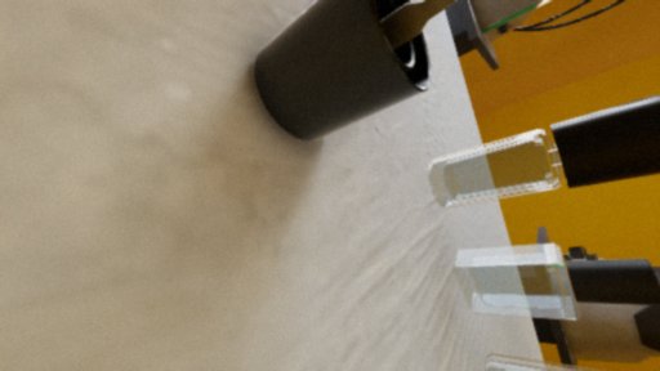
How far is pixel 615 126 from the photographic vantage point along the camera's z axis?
0.109m

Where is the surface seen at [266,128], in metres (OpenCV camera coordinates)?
(-0.018, -0.016, 0.075)

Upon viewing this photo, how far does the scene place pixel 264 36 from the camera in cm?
8.3

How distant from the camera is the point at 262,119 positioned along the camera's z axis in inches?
2.94

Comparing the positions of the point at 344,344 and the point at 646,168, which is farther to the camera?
the point at 646,168

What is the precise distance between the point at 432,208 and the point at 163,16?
0.143 metres

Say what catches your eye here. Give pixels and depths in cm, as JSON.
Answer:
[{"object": "round bottle", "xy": [520, 175], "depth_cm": 13.0}, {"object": "square bottle", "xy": [504, 291], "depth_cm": 14.4}, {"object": "black dropper cap", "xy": [377, 71], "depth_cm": 5.7}]

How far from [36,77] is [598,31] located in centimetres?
181.5

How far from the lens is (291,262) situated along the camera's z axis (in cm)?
7.2

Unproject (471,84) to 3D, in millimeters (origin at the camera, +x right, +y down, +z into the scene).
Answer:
(785, -563, 1515)

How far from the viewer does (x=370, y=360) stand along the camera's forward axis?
0.086m

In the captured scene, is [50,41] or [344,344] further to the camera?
[344,344]

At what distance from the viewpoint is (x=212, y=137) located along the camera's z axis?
6.2 cm

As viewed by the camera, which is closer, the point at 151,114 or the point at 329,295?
the point at 151,114

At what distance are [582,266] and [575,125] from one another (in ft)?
0.215

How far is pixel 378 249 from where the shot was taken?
104mm

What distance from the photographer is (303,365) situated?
0.067 meters

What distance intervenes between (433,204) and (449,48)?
0.220m
